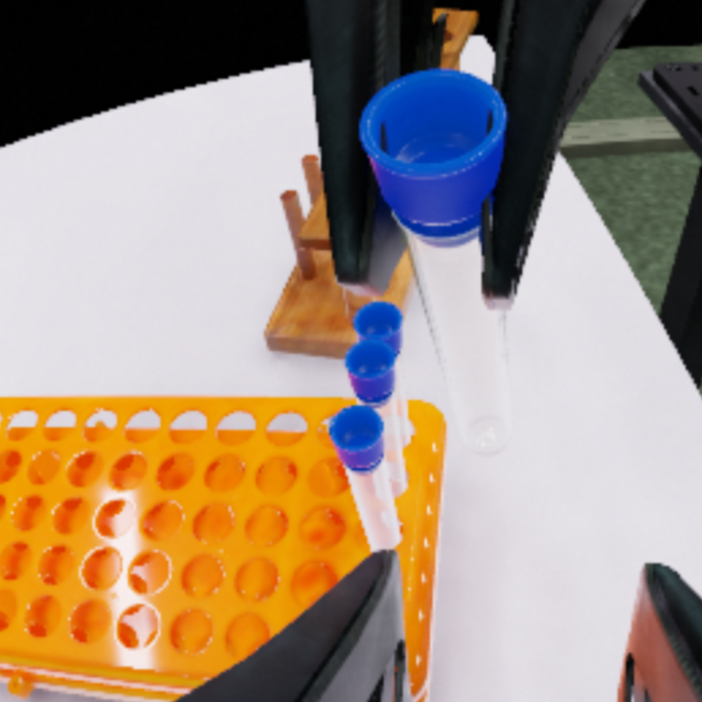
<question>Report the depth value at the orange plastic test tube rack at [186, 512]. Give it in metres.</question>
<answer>~0.288 m</answer>
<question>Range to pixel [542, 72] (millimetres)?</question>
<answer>~79 mm</answer>
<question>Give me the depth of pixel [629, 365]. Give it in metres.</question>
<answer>~0.359 m</answer>
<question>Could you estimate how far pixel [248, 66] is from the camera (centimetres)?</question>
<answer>~153.1 cm</answer>
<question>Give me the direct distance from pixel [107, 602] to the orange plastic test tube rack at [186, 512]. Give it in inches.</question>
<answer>~1.9 in</answer>
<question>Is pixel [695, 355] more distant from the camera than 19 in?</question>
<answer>Yes</answer>
